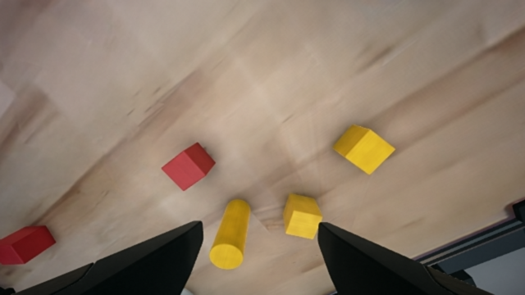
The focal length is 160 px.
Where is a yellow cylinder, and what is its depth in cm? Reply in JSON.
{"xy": [227, 247], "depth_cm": 12.8}
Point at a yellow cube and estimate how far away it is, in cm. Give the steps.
Pixel: (358, 148)
Edge pixels: (352, 162), (375, 133)
Apparent size = √((375 − 352)² + (162 − 133)²) = 37 px
Actual size ≈ 3.0 cm
Distance = focal length × actual size ÷ apparent size = 160 × 3.0 ÷ 37 = 13.0 cm
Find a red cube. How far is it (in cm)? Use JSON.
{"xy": [11, 252], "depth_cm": 18.0}
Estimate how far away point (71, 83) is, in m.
0.151
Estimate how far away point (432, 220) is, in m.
0.185
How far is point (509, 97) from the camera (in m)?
0.143
